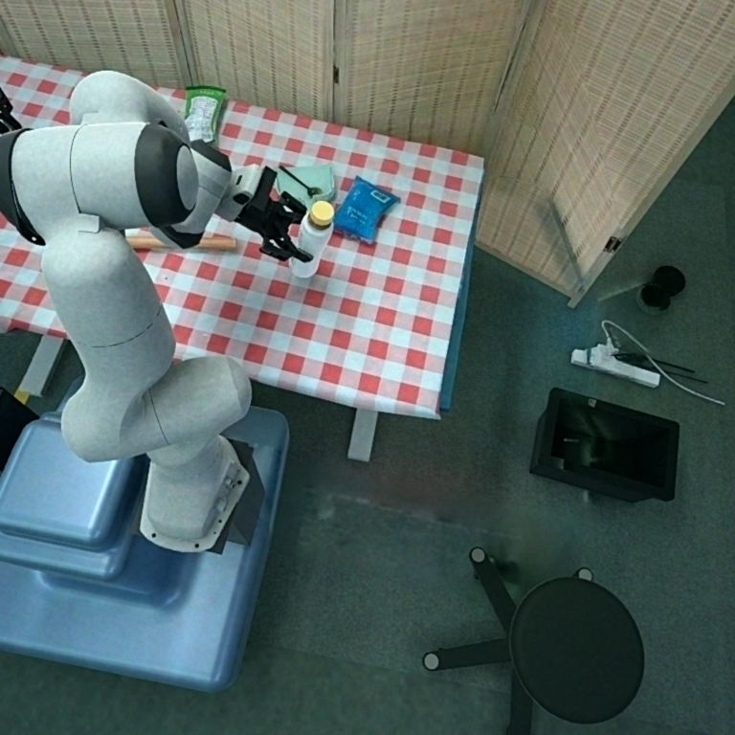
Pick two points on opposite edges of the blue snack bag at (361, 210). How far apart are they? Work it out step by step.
True size ≈ 9.2 cm
Opposite edges: (343, 200), (378, 220)
Size in the image = √((378 − 343)² + (220 − 200)²) = 40 px
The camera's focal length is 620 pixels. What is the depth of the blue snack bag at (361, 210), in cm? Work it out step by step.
Depth = focal length × true size / size in the image = 620 × 9.2 / 40 = 142.6 cm
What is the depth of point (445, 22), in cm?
144.8
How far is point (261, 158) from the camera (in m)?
1.495
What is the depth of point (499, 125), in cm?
180.6
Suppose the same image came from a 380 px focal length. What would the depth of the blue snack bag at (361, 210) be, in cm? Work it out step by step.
Depth = focal length × true size / size in the image = 380 × 9.2 / 40 = 87.4 cm
